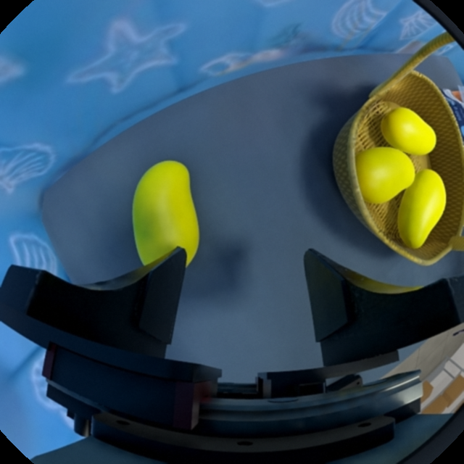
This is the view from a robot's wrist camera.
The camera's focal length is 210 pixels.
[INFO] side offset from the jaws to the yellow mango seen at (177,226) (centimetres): 6 to the left
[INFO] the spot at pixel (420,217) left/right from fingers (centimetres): 22 to the right
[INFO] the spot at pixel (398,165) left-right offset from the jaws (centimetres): 17 to the right
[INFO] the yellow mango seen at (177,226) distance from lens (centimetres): 18
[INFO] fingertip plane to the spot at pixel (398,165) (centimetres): 9
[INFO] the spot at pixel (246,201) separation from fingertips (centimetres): 10
